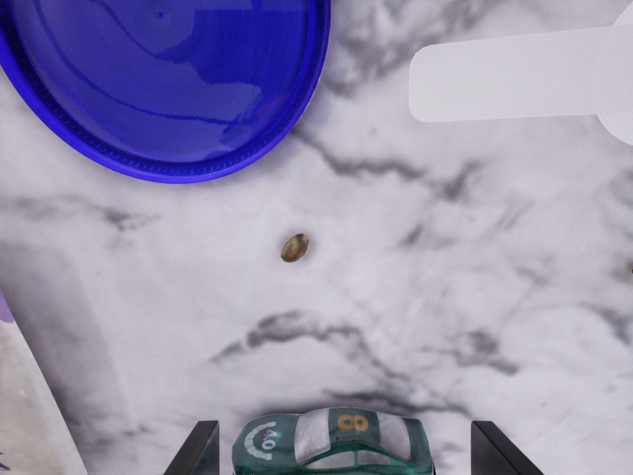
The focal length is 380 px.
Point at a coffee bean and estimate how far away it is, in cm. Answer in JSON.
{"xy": [290, 255], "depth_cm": 12.1}
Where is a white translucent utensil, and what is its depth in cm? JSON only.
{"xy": [598, 87], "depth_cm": 7.6}
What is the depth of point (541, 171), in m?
0.115
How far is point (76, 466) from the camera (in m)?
0.145
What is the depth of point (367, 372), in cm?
14.5
